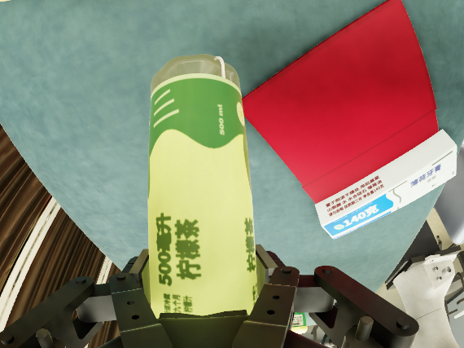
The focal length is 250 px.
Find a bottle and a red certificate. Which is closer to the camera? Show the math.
Bottle: at (214, 212), depth ≈ 11.2 cm
Red certificate: at (378, 71), depth ≈ 20.2 cm
Depths: 11.2 < 20.2
Answer: bottle
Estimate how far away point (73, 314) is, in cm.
91.4
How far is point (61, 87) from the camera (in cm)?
25.7
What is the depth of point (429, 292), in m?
0.40
